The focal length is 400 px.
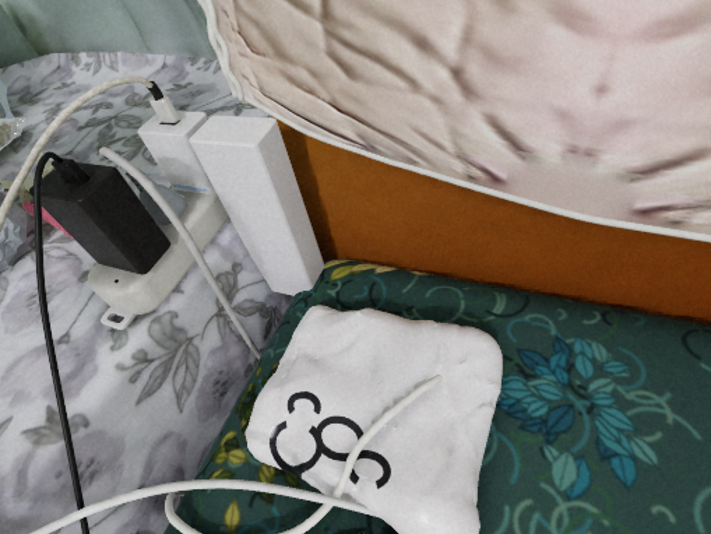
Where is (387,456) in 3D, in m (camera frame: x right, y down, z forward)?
(0.018, 0.108, 0.227)

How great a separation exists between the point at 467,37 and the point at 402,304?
0.681 feet

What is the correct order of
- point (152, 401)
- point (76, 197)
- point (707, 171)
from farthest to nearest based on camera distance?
point (152, 401) → point (76, 197) → point (707, 171)

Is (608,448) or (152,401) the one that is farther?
(152,401)

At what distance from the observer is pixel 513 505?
22.7 cm

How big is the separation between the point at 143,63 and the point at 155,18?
68mm

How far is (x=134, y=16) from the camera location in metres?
0.53

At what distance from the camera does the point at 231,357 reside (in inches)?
13.71

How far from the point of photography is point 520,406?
0.26 metres

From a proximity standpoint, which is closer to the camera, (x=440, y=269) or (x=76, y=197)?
(x=76, y=197)

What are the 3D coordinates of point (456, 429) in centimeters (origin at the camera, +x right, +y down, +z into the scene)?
(5.8, 9.4, 23.1)

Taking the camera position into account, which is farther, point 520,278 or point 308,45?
point 520,278

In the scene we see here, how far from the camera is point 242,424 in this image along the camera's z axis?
28.4 centimetres

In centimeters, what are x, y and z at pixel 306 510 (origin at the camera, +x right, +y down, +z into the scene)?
(-3.0, 14.9, 24.0)

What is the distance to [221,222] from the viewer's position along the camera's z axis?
0.32 meters

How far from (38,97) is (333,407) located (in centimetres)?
65.9

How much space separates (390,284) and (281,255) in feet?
0.31

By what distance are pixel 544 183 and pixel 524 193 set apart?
13 millimetres

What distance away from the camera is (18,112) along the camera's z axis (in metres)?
0.56

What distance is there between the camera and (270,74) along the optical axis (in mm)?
235

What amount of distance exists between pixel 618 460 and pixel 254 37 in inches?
12.48

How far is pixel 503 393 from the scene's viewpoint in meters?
0.27

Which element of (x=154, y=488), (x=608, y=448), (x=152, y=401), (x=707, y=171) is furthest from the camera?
(x=152, y=401)
